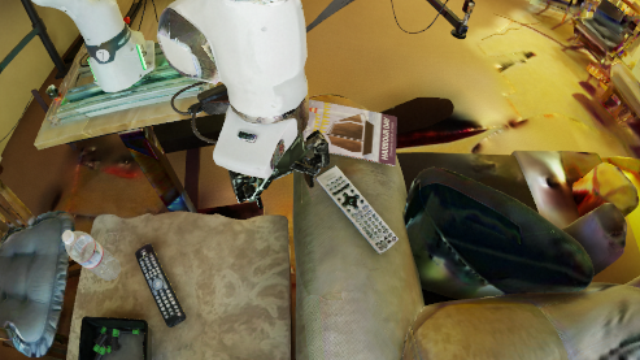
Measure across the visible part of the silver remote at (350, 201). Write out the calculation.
Actual size ≈ 19.0 cm
Opposite edges: (324, 170), (389, 247)
Size in pixels = √((389 - 324)² + (247 - 170)²) = 101 px
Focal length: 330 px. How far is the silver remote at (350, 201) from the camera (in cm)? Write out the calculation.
Depth = focal length · actual size / size in pixels = 330 · 19.0 / 101 = 62.1 cm
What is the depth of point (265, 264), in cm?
71.2
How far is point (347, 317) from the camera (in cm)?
50.5
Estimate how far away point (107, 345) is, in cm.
58.9
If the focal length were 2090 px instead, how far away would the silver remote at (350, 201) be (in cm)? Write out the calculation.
Depth = focal length · actual size / size in pixels = 2090 · 19.0 / 101 = 393.2 cm
